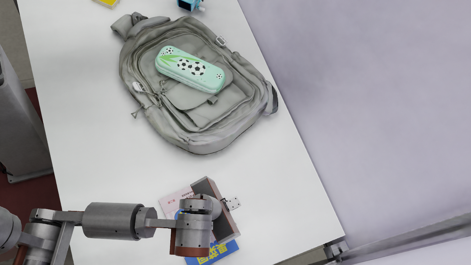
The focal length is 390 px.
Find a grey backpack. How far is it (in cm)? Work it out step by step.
Pixel: (190, 121)
Edge pixels: (119, 17), (238, 136)
Size in pixels = √((238 - 119)² + (136 - 17)²) = 168 px
True size ≈ 51.5 cm
Depth = focal length × true size / size in pixels = 390 × 51.5 / 168 = 119.6 cm
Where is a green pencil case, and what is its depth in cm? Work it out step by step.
Pixel: (214, 76)
Edge pixels: (157, 55), (222, 85)
Size in pixels = √((222 - 157)² + (85 - 55)²) = 72 px
True size ≈ 20.9 cm
Depth = focal length × true size / size in pixels = 390 × 20.9 / 72 = 113.2 cm
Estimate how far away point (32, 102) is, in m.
1.50
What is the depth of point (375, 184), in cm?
91.9
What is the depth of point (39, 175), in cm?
138.3
